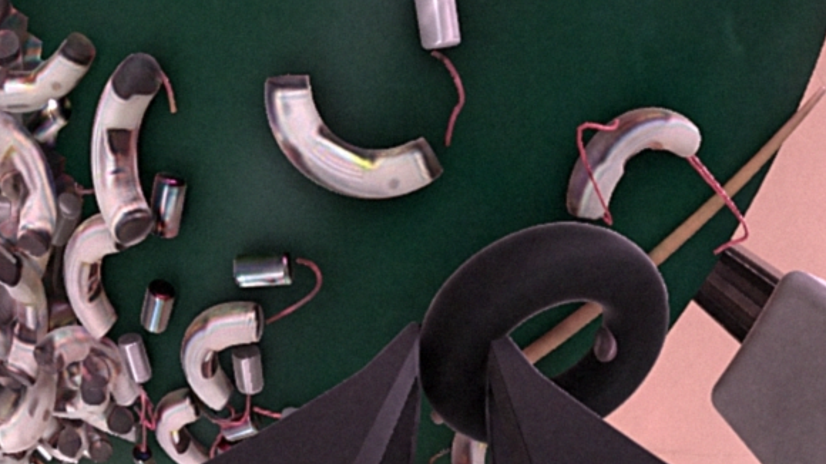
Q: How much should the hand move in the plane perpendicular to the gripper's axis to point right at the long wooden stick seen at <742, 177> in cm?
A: Right: 12.3 cm / up: 2.8 cm.
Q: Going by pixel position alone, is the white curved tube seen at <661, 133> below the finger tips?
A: No.
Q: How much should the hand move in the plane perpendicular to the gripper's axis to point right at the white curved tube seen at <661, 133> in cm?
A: Right: 6.8 cm / up: 4.9 cm.
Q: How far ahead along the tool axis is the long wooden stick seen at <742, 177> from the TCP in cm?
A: 6.2 cm.
